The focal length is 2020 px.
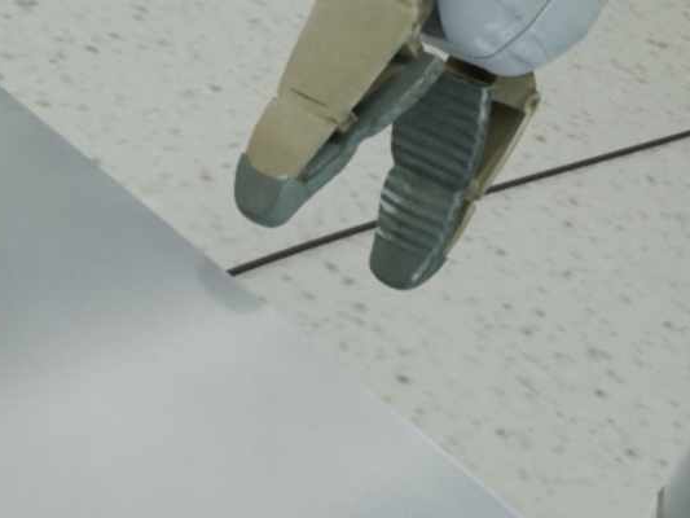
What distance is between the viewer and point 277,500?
66.4 cm

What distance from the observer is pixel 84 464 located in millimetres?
650

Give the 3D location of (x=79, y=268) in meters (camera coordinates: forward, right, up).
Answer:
(0.736, -0.097, -0.004)

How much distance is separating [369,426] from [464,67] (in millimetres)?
152

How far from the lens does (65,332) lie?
0.703 meters

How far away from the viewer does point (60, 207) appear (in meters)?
0.765

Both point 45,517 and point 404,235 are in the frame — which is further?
point 404,235

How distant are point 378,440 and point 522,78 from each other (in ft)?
0.515

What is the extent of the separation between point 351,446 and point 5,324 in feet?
0.415

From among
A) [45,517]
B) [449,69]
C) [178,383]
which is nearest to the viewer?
[45,517]

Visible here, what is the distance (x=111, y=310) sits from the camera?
0.722 meters

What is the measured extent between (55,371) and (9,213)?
0.092 meters

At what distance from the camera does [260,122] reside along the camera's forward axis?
72.6cm

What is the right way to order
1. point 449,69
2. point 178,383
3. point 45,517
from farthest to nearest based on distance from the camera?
point 449,69 > point 178,383 > point 45,517

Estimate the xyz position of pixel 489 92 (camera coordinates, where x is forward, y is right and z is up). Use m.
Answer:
(0.753, 0.054, 0.062)

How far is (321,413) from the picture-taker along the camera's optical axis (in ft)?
2.326

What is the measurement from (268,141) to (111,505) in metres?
0.153

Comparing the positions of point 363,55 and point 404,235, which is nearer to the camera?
point 363,55

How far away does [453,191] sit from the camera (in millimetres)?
768

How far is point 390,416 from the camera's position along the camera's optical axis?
0.720 meters

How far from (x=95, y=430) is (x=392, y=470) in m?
0.105

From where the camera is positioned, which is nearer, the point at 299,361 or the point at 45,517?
the point at 45,517

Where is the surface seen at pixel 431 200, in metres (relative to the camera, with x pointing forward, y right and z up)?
(0.772, 0.033, 0.022)
